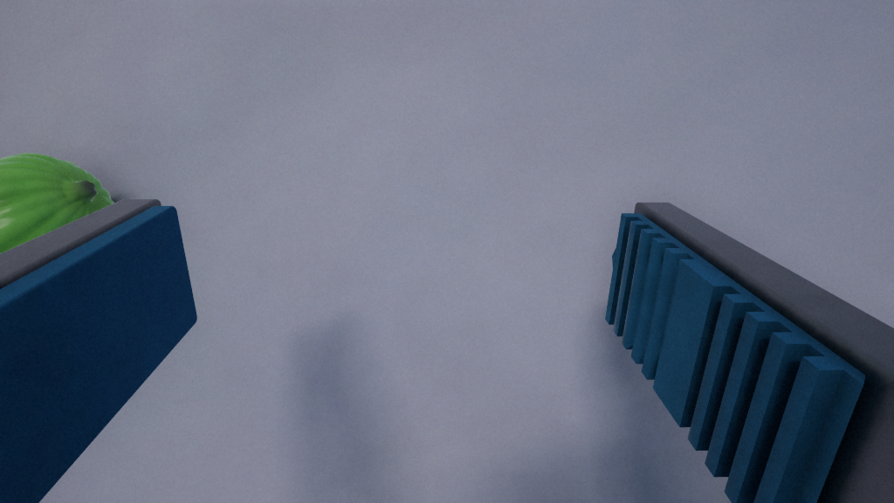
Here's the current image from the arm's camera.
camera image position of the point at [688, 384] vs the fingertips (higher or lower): lower
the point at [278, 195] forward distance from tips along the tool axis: 7.2 centimeters
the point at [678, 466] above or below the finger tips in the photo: below
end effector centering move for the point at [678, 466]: 6.4 centimeters right, 5.9 centimeters down
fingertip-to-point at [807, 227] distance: 10.4 centimeters
